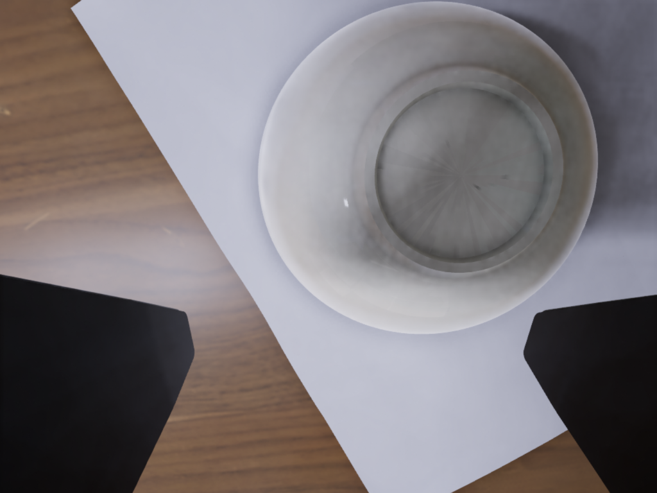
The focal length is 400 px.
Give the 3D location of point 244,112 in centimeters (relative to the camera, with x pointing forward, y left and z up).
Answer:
(17.5, 3.7, 5.9)

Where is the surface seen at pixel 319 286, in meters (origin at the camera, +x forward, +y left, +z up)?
(0.152, 0.003, -0.015)

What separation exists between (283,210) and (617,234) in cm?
15.5

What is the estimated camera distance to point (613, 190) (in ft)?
0.594

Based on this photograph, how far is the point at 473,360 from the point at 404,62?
0.139 m

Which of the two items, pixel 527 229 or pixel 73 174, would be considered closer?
pixel 527 229

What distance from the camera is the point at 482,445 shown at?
200 mm

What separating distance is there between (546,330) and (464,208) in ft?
0.172

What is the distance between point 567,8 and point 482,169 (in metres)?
0.107

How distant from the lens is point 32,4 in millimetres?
170

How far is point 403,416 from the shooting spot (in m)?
0.198

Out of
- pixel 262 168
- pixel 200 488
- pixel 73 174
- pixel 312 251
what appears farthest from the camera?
pixel 200 488

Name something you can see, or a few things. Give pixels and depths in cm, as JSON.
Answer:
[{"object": "white bowl", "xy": [418, 187], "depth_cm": 11.9}]

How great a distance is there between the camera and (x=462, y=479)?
0.200 metres

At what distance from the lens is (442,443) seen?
0.200m

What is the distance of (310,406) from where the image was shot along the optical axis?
0.654 feet

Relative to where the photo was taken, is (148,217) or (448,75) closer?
(448,75)

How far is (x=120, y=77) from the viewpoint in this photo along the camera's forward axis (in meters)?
0.173
